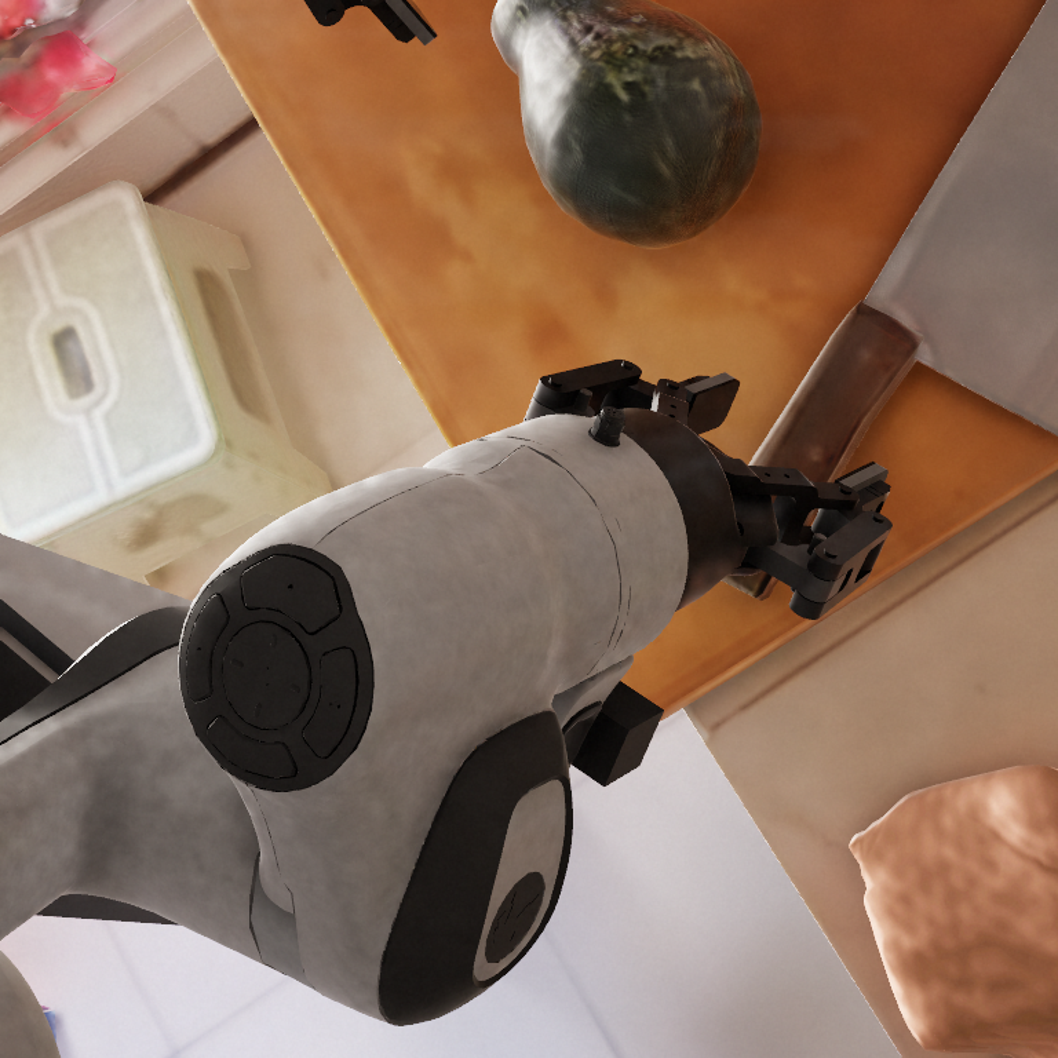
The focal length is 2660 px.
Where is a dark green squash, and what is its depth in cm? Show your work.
Pixel: (663, 88)
Edges: (526, 142), (747, 72)
Size in the image = sqrt((747 - 526)**2 + (142 - 72)**2) = 232 px
Real size ~ 9.5 cm
Distance = focal length * real size / size in the image = 2660 * 9.5 / 232 = 108.9 cm
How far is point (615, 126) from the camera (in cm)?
105.7
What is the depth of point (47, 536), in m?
1.919
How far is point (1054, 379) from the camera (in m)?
1.079
